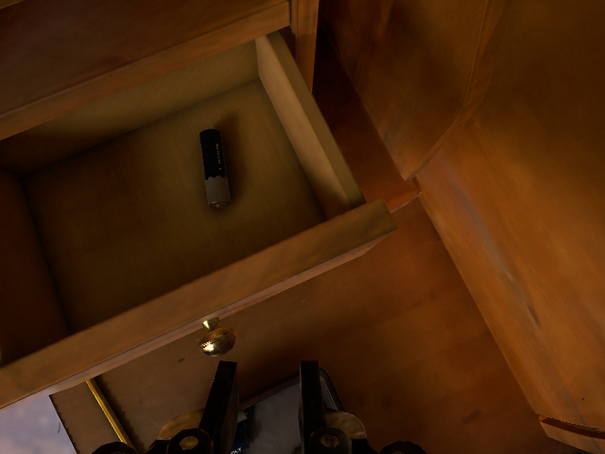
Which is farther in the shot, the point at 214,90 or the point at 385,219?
the point at 214,90

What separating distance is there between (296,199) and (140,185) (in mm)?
104

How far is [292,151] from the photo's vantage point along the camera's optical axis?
0.880 ft

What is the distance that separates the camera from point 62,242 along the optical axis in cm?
25.6

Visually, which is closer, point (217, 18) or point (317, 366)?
point (317, 366)

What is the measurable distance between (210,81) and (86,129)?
0.273ft

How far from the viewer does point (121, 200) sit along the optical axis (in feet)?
0.857

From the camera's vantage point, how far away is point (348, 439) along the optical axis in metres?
0.112

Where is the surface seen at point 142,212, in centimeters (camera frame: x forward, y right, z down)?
(26.0, -10.5, -1.0)

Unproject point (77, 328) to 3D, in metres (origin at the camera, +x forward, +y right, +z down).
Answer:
(0.245, -0.140, 0.063)

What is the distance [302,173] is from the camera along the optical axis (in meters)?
0.265

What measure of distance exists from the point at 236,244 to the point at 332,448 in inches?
6.40

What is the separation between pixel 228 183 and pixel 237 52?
81mm

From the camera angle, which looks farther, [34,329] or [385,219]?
[34,329]

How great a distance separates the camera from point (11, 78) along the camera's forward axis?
0.187 meters

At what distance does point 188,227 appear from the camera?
10.15 inches

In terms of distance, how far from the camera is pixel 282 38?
0.704 feet

